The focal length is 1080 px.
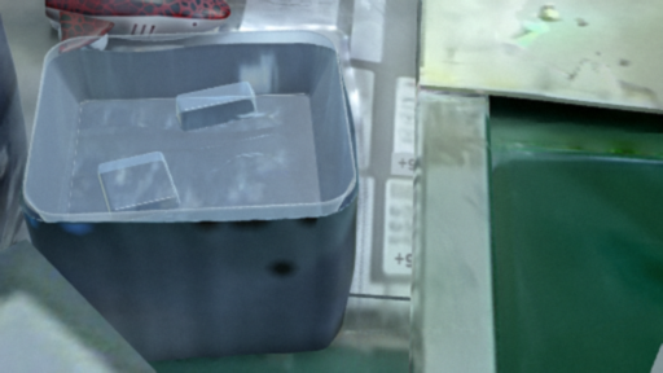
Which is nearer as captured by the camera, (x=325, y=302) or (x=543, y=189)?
(x=325, y=302)

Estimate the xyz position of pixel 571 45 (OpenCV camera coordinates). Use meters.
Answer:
(0.223, -0.130, 1.006)

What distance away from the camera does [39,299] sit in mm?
437

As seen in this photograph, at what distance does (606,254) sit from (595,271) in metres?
0.022

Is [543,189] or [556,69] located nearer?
[543,189]

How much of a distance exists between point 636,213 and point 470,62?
0.202m

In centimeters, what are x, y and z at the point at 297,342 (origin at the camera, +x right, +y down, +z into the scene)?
(-2.4, 10.7, 74.6)

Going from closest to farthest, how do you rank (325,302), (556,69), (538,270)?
1. (325,302)
2. (538,270)
3. (556,69)

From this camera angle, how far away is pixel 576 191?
36.11 inches

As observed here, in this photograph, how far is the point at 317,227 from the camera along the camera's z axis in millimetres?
661

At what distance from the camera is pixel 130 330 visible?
2.367 ft

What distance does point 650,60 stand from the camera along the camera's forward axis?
3.274 ft

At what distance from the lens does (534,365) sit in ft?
2.579

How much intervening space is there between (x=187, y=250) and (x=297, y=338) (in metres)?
0.118

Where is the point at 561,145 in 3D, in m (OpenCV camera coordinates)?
(0.203, -0.036, 0.958)

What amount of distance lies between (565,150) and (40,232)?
0.489 metres

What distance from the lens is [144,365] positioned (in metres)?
0.415

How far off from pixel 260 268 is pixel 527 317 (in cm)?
23.8

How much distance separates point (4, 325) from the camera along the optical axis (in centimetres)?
42.7

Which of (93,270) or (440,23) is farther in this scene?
(440,23)

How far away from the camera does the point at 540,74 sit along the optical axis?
3.191 ft

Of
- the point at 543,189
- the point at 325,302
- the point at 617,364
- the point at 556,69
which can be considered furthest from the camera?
the point at 556,69

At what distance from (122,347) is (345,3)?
2.254 feet
